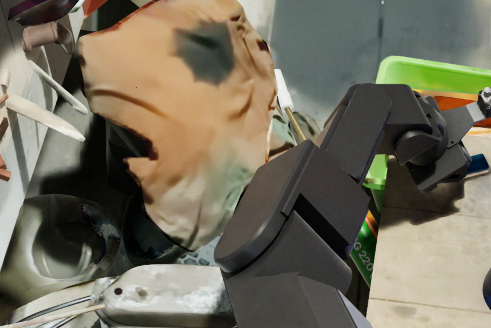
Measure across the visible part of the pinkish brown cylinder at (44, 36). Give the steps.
Real span ~ 5.6 cm
Edge pixels: (22, 36), (72, 38)
Span in pixels = sqrt((72 - 22)**2 + (38 - 36)**2) = 50 px
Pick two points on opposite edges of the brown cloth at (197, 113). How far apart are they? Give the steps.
Real span ~ 26.2 cm
Edge pixels: (142, 6), (239, 195)
Span in pixels = sqrt((239 - 142)**2 + (195 - 6)**2) = 212 px
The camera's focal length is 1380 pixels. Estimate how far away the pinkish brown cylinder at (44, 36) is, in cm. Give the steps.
Depth = focal length * real span / span in pixels = 1380 * 5.6 / 50 = 154.6 cm
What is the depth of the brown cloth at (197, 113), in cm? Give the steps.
Depth = focal length * real span / span in pixels = 1380 * 26.2 / 212 = 170.5 cm
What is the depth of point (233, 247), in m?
1.303
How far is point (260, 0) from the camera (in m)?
2.234
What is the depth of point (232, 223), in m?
1.362
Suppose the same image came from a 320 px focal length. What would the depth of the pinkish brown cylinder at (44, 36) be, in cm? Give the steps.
Depth = focal length * real span / span in pixels = 320 * 5.6 / 50 = 35.8 cm
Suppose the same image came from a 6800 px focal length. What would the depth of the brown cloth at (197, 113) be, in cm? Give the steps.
Depth = focal length * real span / span in pixels = 6800 * 26.2 / 212 = 840.4 cm
